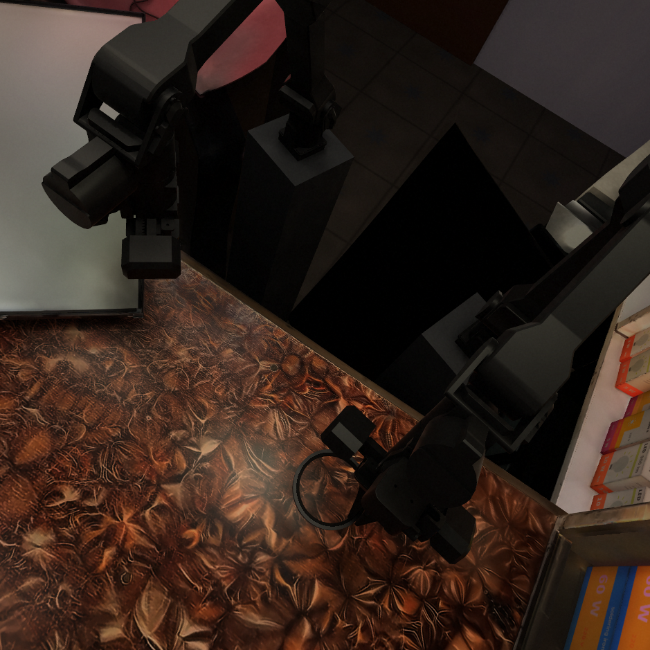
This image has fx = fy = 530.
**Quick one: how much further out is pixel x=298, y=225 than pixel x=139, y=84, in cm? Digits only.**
62.2

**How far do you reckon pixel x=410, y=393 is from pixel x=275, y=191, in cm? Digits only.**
44.1

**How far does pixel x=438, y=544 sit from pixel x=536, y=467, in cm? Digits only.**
91.2

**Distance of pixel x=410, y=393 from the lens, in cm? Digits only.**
95.4

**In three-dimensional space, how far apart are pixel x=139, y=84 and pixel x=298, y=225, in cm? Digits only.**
63.0

